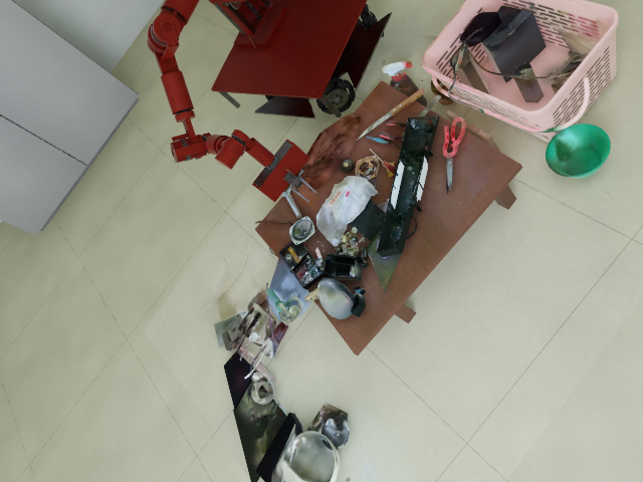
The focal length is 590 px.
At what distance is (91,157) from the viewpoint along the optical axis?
299.1 centimetres

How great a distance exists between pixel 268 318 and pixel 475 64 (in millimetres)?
1028

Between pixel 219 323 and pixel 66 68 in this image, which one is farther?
pixel 66 68

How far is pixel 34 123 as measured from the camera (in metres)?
2.749

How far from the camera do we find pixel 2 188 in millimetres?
2795

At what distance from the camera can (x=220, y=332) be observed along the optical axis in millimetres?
2073

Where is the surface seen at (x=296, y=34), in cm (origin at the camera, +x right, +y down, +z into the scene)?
(-8.7, -73.0, 207.1)

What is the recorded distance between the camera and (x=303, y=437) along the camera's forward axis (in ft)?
5.477

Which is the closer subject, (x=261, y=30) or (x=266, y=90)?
(x=266, y=90)

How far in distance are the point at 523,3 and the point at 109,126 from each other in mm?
2094

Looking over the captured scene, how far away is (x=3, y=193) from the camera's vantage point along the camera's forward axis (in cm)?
280.8

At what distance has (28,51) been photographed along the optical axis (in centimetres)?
259.8

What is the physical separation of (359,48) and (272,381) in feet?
3.866

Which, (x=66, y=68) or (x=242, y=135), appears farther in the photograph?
(x=66, y=68)

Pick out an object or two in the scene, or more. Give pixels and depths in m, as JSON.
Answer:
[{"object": "black tray", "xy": [314, 272], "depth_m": 1.744}, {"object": "black plastic housing", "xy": [415, 154], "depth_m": 1.699}, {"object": "silvery-grey oval shell", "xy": [339, 307], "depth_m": 1.568}]

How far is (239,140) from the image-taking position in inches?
60.47

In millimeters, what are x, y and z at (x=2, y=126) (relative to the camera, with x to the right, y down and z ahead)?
(-1455, -525, 2671)

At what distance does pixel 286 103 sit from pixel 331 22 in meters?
0.334
